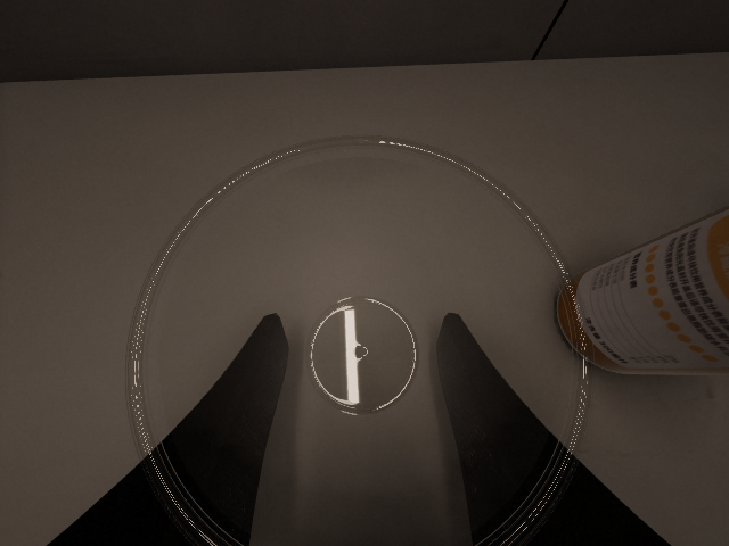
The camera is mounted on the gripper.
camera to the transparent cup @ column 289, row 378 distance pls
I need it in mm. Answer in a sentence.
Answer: The camera is separated from the transparent cup @ column 289, row 378 by 100 mm.
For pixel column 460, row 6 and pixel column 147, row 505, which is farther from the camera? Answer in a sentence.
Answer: When pixel column 460, row 6 and pixel column 147, row 505 are compared by camera distance, the farther is pixel column 460, row 6.
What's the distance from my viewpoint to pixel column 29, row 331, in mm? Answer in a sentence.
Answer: As far as I can tell, pixel column 29, row 331 is 135 mm from the camera.
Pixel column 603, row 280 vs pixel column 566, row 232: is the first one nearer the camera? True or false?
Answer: True
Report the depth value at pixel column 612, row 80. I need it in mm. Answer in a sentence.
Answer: From where the picture was taken, pixel column 612, row 80 is about 195 mm away.
